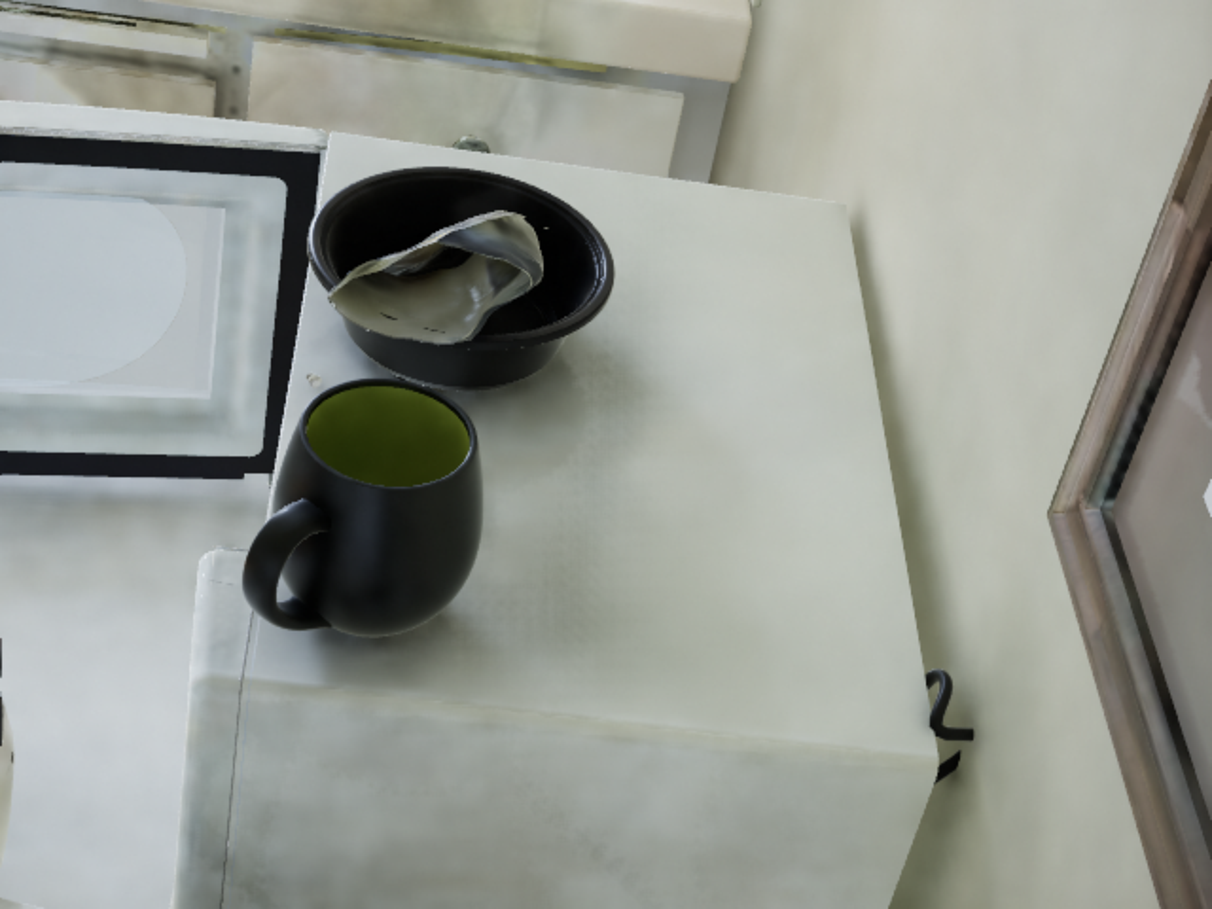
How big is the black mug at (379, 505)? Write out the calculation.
True span ≈ 12.8 cm
Edge pixels: (334, 628), (425, 386)
Span in pixels = √((425 - 334)² + (628 - 386)²) = 259 px
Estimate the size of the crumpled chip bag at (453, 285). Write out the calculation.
True span ≈ 11.0 cm
Edge pixels: (360, 326), (539, 248)
Span in pixels = √((539 - 360)² + (326 - 248)²) = 195 px
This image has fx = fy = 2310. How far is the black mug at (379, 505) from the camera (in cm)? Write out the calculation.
Distance = focal length × true span / span in pixels = 2310 × 12.8 / 259 = 114.2 cm
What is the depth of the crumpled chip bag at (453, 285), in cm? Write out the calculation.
Distance = focal length × true span / span in pixels = 2310 × 11.0 / 195 = 130.3 cm
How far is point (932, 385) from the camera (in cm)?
133.8
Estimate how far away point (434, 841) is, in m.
1.194
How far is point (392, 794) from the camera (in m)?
1.172
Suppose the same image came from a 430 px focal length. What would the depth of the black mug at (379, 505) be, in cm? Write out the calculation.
Distance = focal length × true span / span in pixels = 430 × 12.8 / 259 = 21.3 cm
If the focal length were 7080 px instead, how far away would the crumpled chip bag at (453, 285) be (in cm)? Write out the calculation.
Distance = focal length × true span / span in pixels = 7080 × 11.0 / 195 = 399.4 cm
